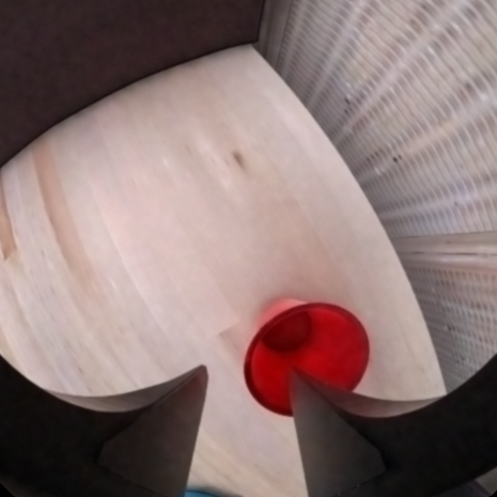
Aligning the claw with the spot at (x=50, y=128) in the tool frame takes 0.24 m to the left and 0.14 m up.
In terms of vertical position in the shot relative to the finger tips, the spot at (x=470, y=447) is further down.
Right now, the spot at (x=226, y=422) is 0.15 m from the gripper tips.
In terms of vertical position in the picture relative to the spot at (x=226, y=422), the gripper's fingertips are further up.
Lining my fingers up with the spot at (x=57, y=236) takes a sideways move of 0.20 m to the left.
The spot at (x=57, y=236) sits 0.20 m from the camera.
